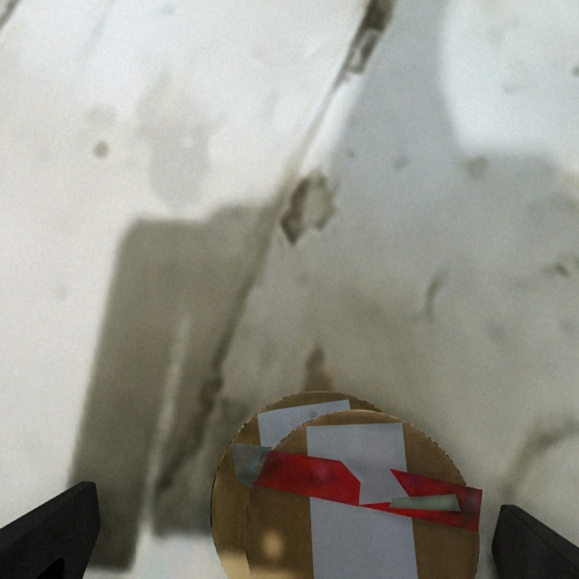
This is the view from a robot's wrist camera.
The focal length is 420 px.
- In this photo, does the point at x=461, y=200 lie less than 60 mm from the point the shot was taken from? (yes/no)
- no
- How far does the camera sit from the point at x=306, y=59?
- 132 mm
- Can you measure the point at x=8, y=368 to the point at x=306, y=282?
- 85 mm
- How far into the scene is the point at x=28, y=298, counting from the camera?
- 118 mm
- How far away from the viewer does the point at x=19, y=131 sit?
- 129 mm
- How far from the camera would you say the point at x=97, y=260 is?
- 120 mm
